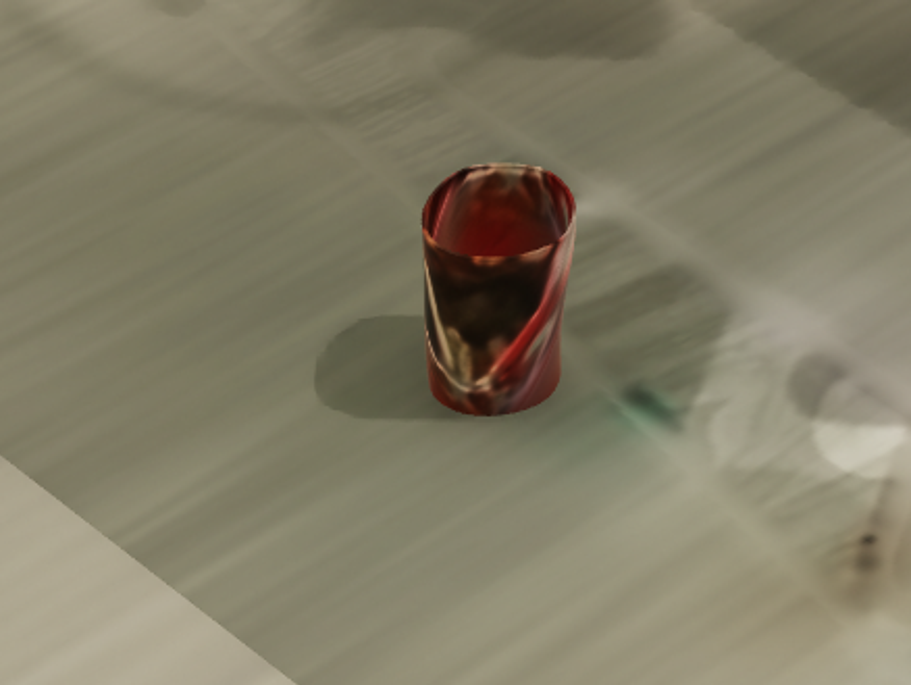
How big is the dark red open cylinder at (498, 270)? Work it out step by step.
Physical size ≈ 10.4 cm
Edge pixels: (498, 165), (498, 415)
Size in pixels = 415 − 165 = 250 px
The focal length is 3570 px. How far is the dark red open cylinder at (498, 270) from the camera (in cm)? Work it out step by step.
Depth = focal length × physical size / size in pixels = 3570 × 10.4 / 250 = 148.5 cm
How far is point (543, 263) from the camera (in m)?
1.434
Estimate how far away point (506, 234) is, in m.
1.499
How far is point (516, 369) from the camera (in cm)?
147.0
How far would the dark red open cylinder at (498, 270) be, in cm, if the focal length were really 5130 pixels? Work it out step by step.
Depth = focal length × physical size / size in pixels = 5130 × 10.4 / 250 = 213.4 cm
